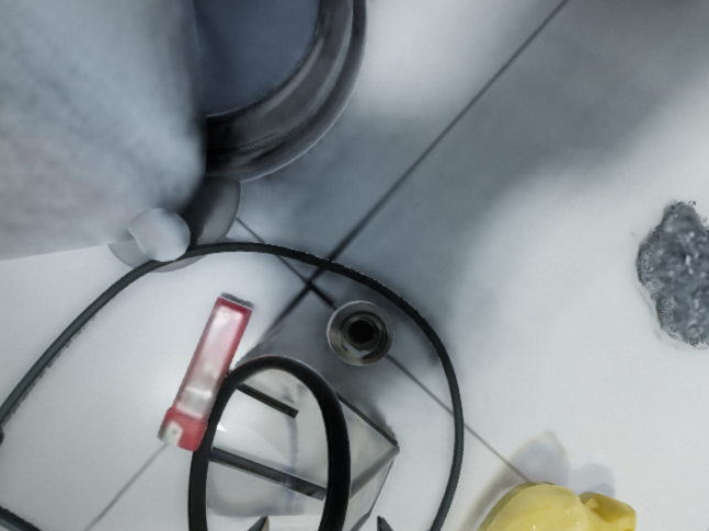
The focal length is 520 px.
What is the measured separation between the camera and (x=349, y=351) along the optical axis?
0.279 m

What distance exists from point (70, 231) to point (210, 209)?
16.2cm

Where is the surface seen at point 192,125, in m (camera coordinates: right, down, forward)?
(-0.051, -0.044, 0.164)

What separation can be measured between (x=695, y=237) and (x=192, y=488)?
0.327 meters

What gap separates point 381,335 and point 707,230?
0.216 m

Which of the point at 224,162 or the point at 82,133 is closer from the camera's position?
the point at 82,133

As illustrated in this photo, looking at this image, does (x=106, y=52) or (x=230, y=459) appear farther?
(x=230, y=459)

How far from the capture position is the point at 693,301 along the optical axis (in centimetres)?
31.2

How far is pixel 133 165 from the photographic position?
0.381ft

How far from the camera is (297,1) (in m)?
0.268

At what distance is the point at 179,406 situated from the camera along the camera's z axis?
0.279 meters

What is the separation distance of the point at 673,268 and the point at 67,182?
32.8cm

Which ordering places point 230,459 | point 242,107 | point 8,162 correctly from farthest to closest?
point 230,459
point 242,107
point 8,162

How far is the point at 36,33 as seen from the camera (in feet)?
0.173

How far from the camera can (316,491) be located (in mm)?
292

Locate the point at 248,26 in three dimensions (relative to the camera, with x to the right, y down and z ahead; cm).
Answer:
(-5.4, -12.0, 26.5)

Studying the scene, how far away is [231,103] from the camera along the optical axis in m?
0.263

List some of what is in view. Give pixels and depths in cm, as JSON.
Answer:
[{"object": "steel wool scourer", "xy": [689, 257], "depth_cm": 31.0}, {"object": "red rectangular block", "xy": [215, 336], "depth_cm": 28.3}, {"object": "small hollow metal cylinder", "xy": [370, 332], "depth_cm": 29.4}]
